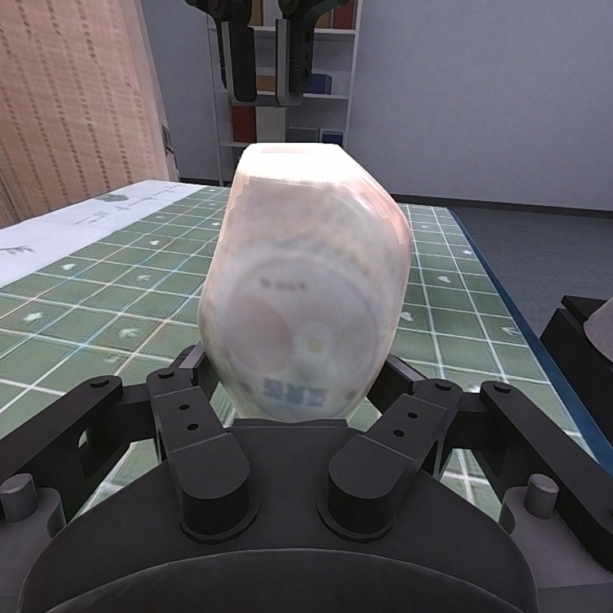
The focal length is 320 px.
Which is the more distant of point column 513, row 455 and point column 130, row 271?
Answer: Farther: point column 130, row 271
Of the two, point column 70, row 289 and point column 96, row 67, which one is farther back?
Answer: Point column 96, row 67 is more distant.
Could you figure out which of point column 305, row 379 and point column 5, row 193 is farther away?
Answer: That's point column 5, row 193.
Find the depth of point column 15, row 384.
Answer: About 8.9 inches from the camera.
Judging from the image, how far is point column 305, row 379 from point column 130, row 271?
Answer: My estimate is 13.2 inches.
How far is point column 70, row 289 from point column 15, row 384?
Answer: Somewhere around 5.4 inches.
how far between point column 5, row 193 and point column 96, row 67
Answer: The distance is about 16.0 inches.
